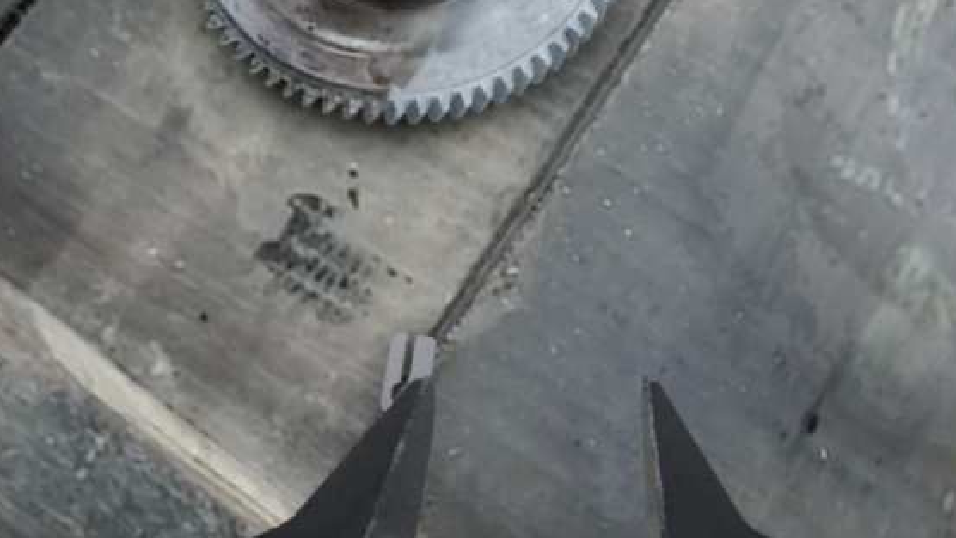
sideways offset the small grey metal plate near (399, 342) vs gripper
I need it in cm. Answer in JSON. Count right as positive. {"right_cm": -4.1}
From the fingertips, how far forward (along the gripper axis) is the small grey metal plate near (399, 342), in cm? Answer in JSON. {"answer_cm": 10.7}
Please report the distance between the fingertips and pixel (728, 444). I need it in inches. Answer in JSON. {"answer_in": 5.4}
